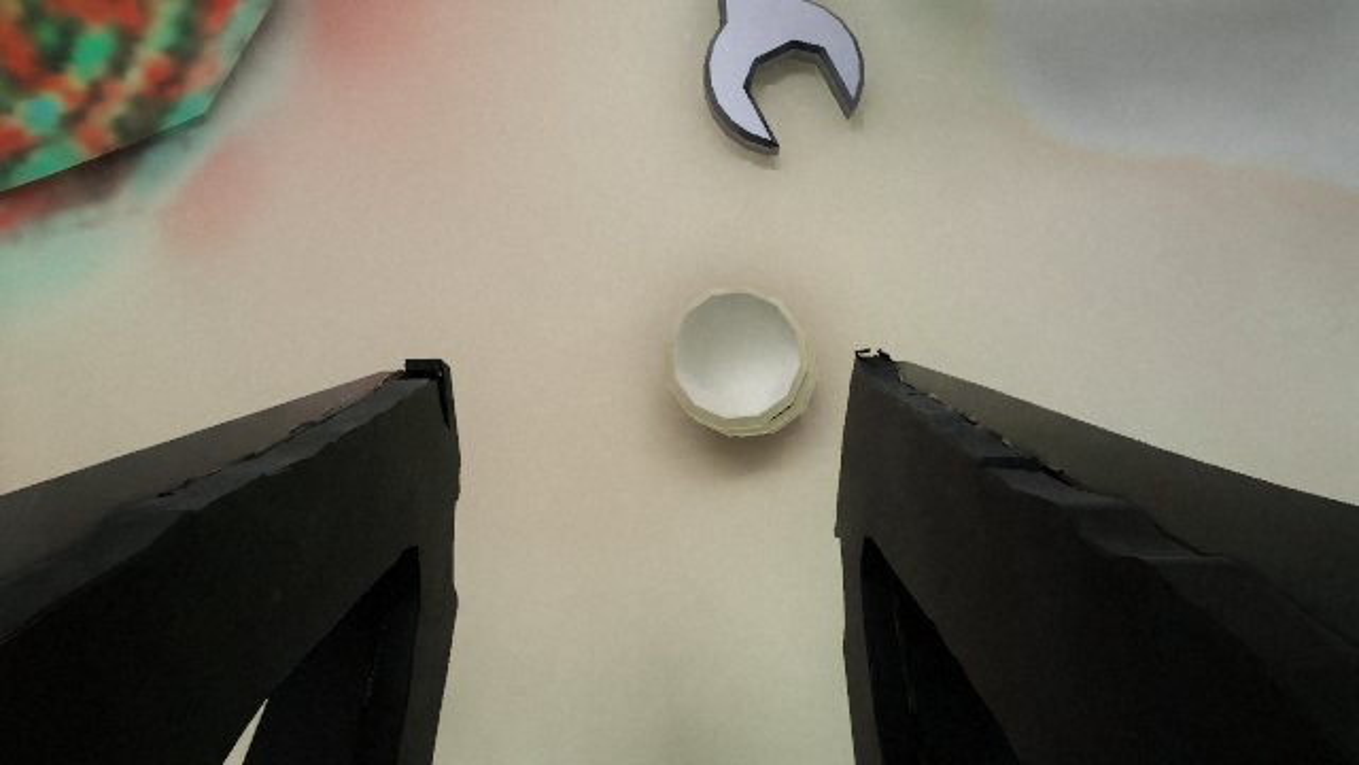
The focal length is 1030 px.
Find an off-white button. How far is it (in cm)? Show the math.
Pixel: (727, 334)
Edge pixels: (664, 365), (804, 351)
Size in pixels = sqrt((804 - 664)^2 + (365 - 351)^2) = 141 px
Physical size: about 1.6 cm
Depth = focal length * physical size / size in pixels = 1030 * 1.6 / 141 = 11.7 cm
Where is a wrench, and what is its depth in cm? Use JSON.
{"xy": [773, 39], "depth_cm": 12.9}
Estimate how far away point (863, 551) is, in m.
0.07
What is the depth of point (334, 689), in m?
0.06
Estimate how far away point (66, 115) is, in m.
0.12
